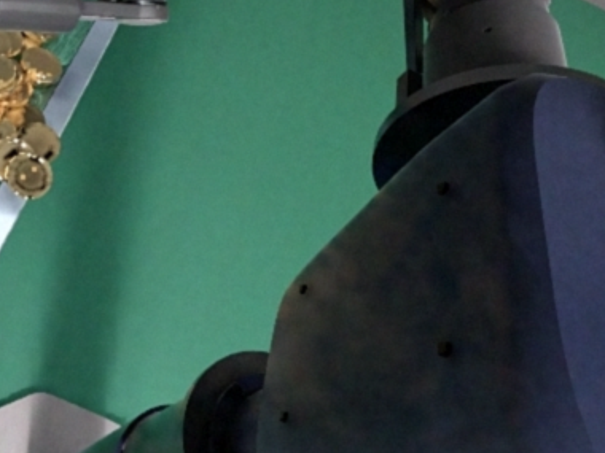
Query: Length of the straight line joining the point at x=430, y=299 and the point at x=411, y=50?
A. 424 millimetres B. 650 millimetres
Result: A.
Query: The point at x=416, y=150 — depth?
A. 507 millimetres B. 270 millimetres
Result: A.
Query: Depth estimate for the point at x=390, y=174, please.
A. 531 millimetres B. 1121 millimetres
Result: A.
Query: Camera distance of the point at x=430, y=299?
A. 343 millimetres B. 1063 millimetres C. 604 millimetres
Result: A.
